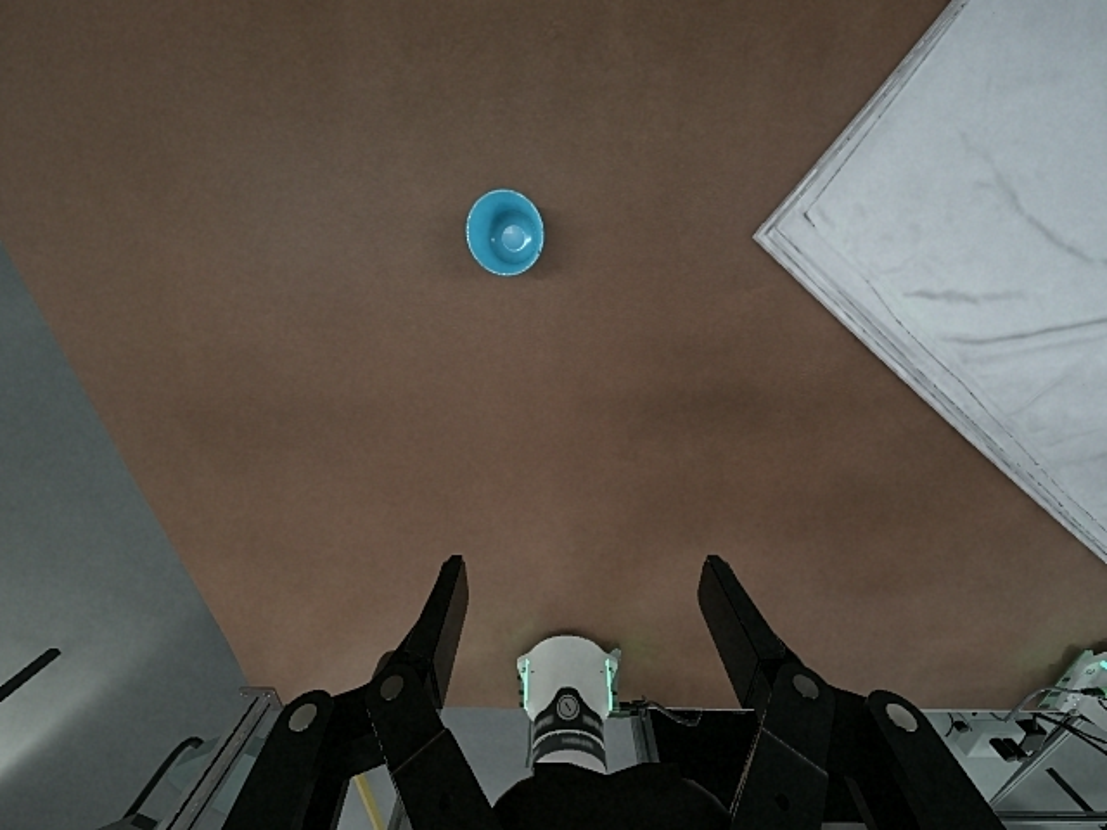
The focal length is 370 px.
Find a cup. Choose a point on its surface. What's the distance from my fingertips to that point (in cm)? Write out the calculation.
Where the fingertips would meet: pixel (581, 551), depth ≈ 14.9 cm
Cup: pixel (492, 241), depth ≈ 42.6 cm
Ahead = object depth − fingertip depth = 42.6 − 14.9 = 27.7 cm
Right of the fingertips ≈ -8.2 cm
Down from the fingertips ≈ -25.6 cm
Total distance = √(ahead² + right² + down²) = √(27.7² + (-8.2)² + (-25.6)²) = 38.6 cm
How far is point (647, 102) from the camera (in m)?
0.379
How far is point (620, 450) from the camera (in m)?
0.540
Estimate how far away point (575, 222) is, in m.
0.423
